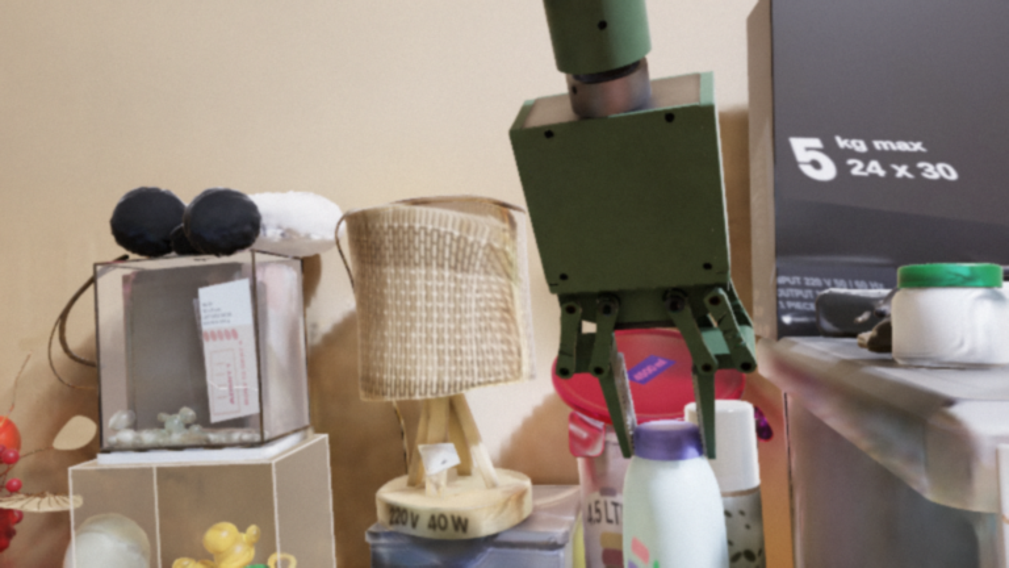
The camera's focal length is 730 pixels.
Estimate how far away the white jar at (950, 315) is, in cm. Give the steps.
True size ≈ 3.7 cm
Opposite edges: (950, 286), (950, 366)
Apparent size = 366 - 286 = 80 px
Depth = focal length * true size / apparent size = 730 * 3.7 / 80 = 33.8 cm
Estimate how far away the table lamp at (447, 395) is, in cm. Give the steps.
True size ≈ 27.2 cm
Opposite edges: (433, 196), (458, 539)
Apparent size = sqrt((458 - 433)^2 + (539 - 196)^2) = 344 px
Depth = focal length * true size / apparent size = 730 * 27.2 / 344 = 57.7 cm
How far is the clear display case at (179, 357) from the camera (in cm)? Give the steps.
True size ≈ 18.0 cm
Opposite edges: (175, 255), (184, 461)
Apparent size = sqrt((184 - 175)^2 + (461 - 255)^2) = 206 px
Depth = focal length * true size / apparent size = 730 * 18.0 / 206 = 63.8 cm
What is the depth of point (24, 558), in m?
0.854
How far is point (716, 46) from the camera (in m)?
0.735
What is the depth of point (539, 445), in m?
0.755
